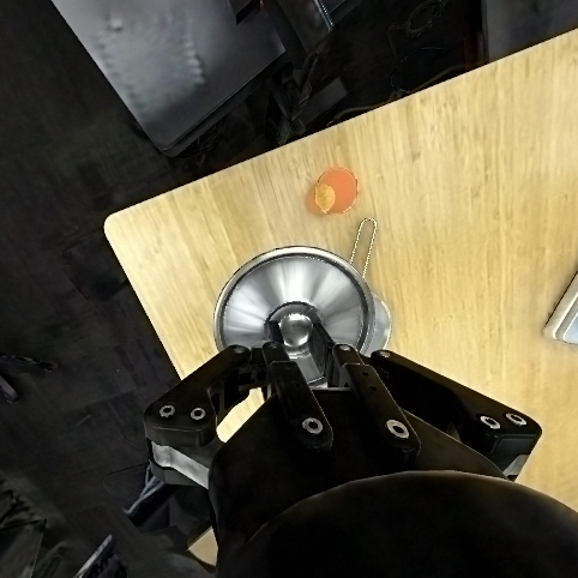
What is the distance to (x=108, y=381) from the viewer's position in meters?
1.01

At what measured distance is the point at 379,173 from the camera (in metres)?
0.29

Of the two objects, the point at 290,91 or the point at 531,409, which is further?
the point at 531,409

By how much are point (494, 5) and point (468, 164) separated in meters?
1.03

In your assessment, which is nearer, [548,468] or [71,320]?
[548,468]

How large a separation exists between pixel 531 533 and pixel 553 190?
16.87 inches

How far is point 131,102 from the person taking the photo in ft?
0.78

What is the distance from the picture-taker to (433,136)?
297mm

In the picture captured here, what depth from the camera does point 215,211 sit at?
268 mm

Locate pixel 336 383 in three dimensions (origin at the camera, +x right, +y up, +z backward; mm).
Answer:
(22, -53, -127)

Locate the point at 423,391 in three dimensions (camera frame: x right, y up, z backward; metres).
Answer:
(0.055, -0.046, -0.108)

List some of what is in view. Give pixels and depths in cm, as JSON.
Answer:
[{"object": "small orange cup", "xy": [337, 181], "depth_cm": 26.4}]

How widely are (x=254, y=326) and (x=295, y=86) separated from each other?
0.929ft

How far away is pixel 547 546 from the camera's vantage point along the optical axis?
30 mm

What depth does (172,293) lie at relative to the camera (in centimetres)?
27.8

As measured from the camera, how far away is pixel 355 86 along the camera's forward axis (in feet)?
3.13

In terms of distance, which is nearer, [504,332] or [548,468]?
[504,332]

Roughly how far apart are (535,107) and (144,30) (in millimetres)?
411
